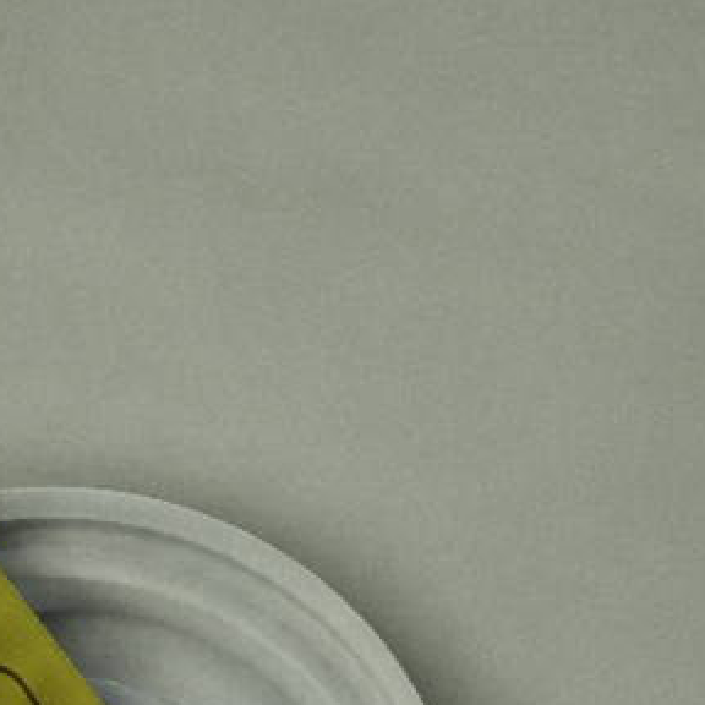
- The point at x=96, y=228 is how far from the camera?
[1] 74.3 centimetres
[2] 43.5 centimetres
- 1
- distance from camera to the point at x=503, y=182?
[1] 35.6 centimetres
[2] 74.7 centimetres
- 2
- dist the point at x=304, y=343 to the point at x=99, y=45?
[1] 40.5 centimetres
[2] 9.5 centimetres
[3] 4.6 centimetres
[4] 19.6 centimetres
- 3
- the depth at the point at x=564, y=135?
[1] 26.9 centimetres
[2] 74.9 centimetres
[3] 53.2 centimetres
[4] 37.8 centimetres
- 2
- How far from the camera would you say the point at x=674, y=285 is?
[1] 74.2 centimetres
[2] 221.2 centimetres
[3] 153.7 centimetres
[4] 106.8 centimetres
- 1
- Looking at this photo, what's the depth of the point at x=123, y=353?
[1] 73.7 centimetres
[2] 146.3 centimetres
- 1
